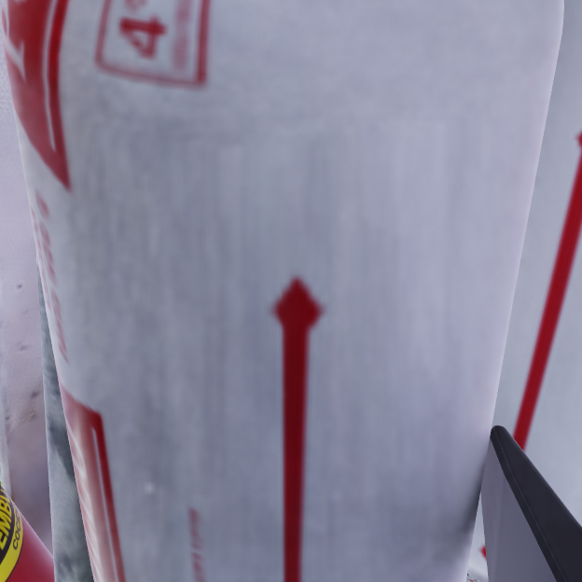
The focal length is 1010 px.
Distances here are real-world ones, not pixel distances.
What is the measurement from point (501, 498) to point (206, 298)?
6.4 centimetres

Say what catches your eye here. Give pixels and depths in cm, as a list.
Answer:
- white sausage (238, 311): 10.1 cm

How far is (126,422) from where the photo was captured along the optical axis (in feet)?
0.385

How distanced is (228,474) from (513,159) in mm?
47

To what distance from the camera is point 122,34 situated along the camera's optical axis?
89mm

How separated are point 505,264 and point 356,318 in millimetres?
23

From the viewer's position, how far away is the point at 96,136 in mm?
95

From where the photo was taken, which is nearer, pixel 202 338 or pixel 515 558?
pixel 202 338

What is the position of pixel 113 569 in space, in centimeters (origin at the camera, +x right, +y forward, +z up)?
(-2.5, 14.1, -3.9)

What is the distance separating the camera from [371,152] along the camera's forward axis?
0.302 ft

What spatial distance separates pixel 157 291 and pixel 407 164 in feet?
0.093

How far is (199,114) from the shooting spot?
0.292 ft

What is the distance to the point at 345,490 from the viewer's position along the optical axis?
11.9 cm

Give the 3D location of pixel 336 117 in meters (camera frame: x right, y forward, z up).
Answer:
(0.004, 0.089, 0.015)

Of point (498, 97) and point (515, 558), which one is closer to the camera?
point (498, 97)

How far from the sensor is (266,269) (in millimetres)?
98

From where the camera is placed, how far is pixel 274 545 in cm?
12.3

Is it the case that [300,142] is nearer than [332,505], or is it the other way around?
[300,142]
